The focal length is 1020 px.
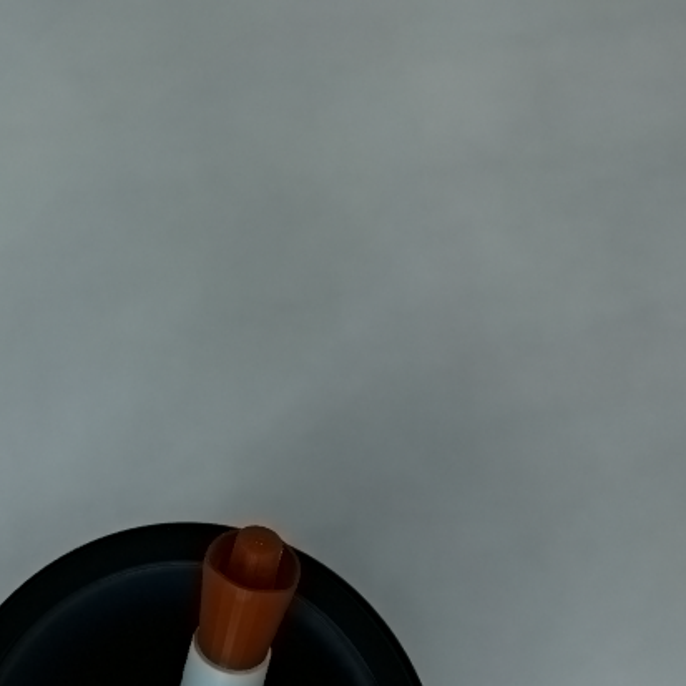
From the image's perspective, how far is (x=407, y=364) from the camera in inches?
13.05

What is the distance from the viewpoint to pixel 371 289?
342mm

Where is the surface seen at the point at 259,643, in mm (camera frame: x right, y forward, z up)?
(-17, 200, -60)

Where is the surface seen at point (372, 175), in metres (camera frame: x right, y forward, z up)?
(0.009, 0.359, 0.057)

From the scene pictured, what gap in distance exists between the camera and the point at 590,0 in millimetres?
388

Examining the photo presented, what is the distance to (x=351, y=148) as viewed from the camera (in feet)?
1.192

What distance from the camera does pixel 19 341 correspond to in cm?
33.4

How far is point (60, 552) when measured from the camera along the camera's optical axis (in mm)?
306

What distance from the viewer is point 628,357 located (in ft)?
1.093

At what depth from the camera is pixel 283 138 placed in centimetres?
36.5

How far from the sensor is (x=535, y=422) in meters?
0.324

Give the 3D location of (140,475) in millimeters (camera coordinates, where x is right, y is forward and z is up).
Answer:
(-65, 316, -43)
